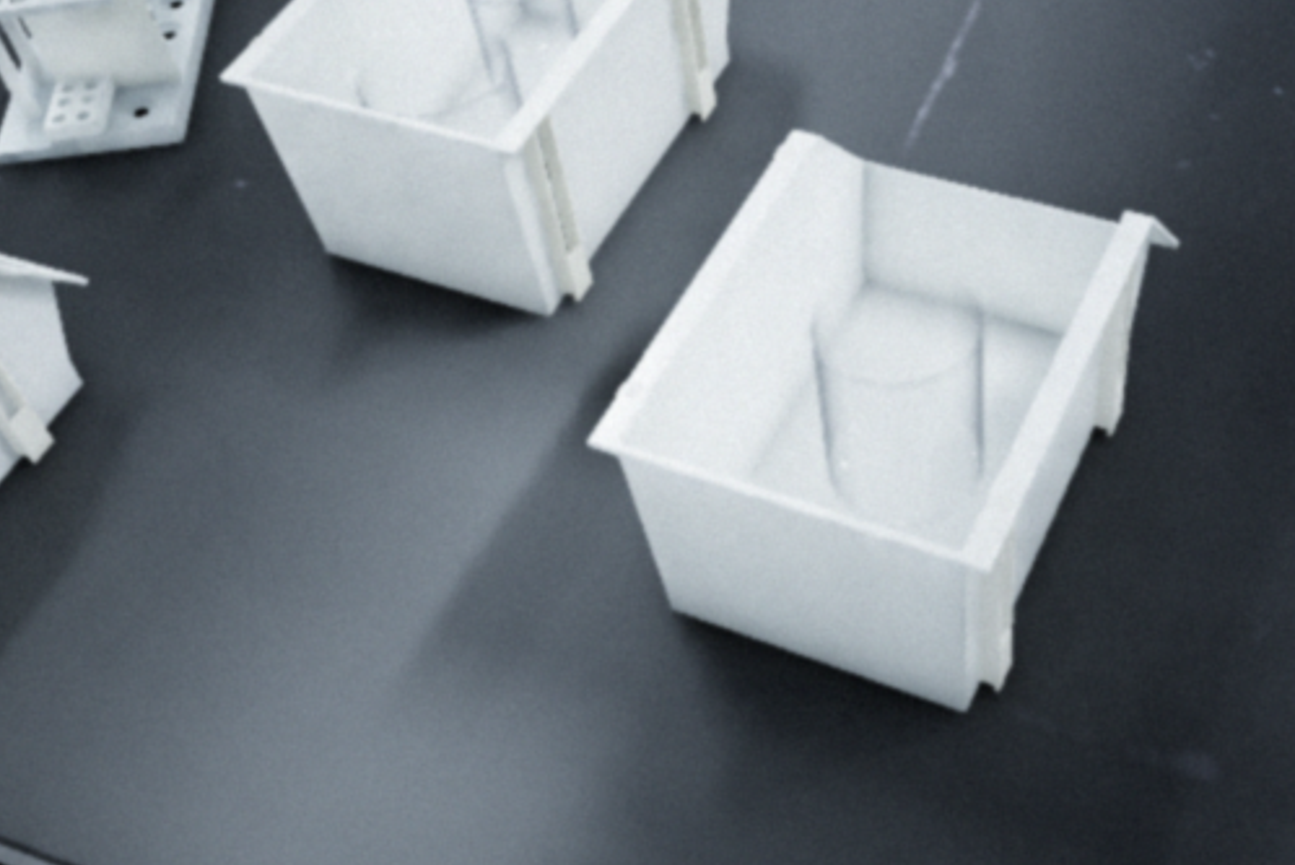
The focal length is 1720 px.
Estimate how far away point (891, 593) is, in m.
0.603
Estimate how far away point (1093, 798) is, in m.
0.626
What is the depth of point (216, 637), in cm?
70.5
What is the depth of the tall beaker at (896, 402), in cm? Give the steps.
Real span ≈ 11.3 cm
Edges: (896, 246), (896, 526)
Span in the image = 526 − 246 = 280 px
Depth = focal length × real span / span in the image = 1720 × 11.3 / 280 = 69.4 cm
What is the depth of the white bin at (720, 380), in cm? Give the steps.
Real span ≈ 17.6 cm
Edges: (664, 326), (1073, 470)
Span in the image = √((1073 − 664)² + (470 − 326)²) = 434 px
Depth = focal length × real span / span in the image = 1720 × 17.6 / 434 = 69.8 cm
